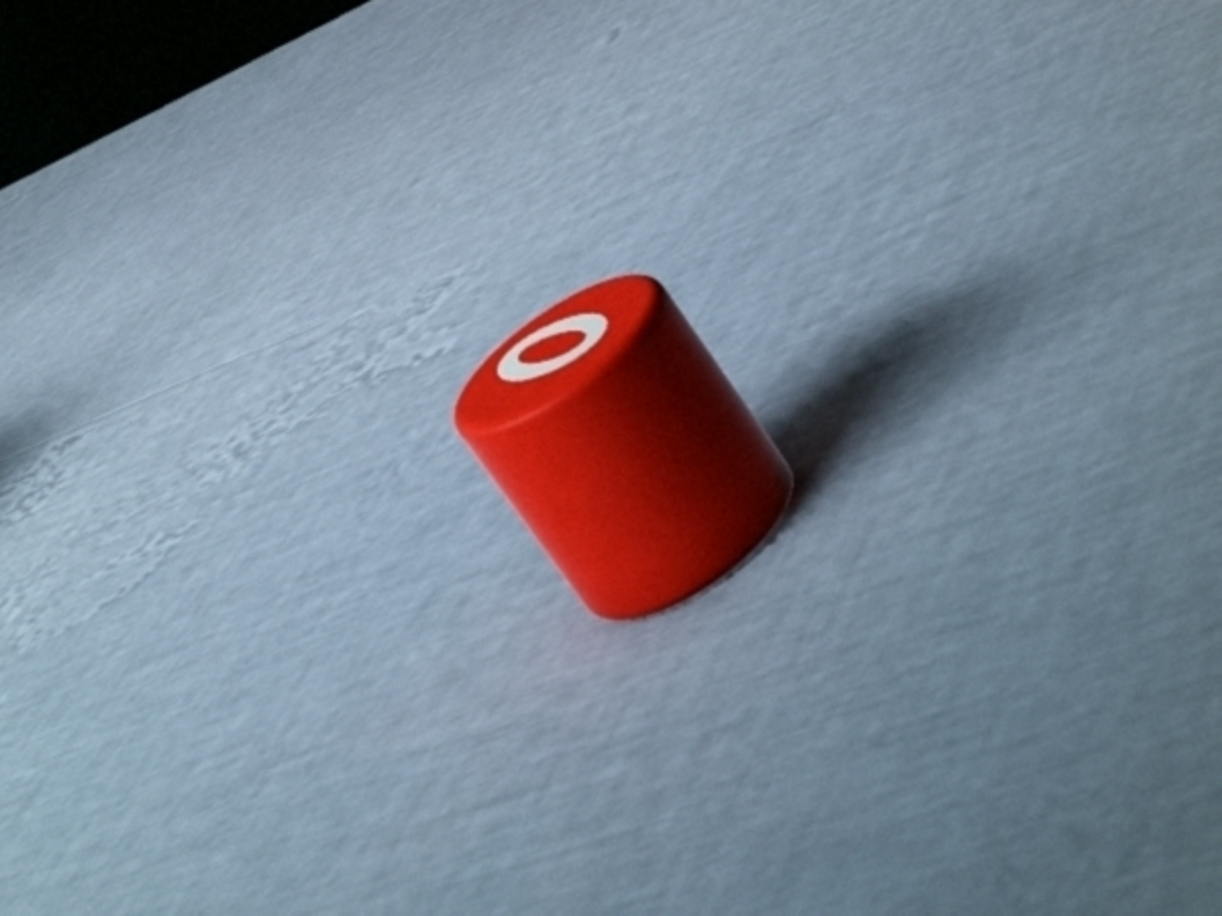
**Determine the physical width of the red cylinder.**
28 millimeters

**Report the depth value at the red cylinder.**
384 millimeters

